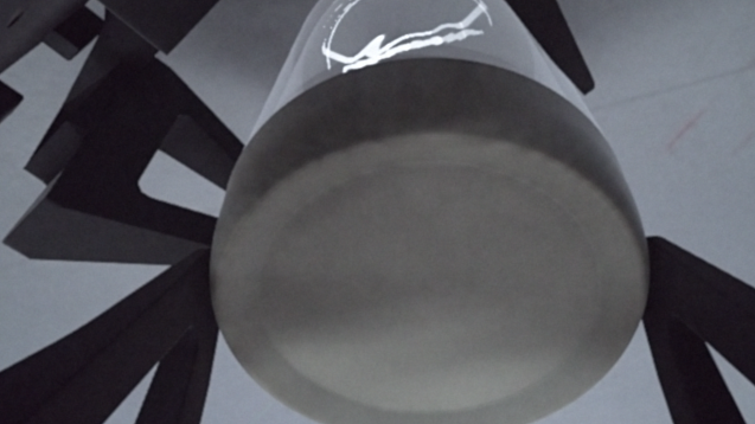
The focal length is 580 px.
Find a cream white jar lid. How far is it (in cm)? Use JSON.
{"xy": [474, 290], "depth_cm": 10.6}
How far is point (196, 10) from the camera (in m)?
0.096
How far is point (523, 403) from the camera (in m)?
0.120
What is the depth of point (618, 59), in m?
0.198
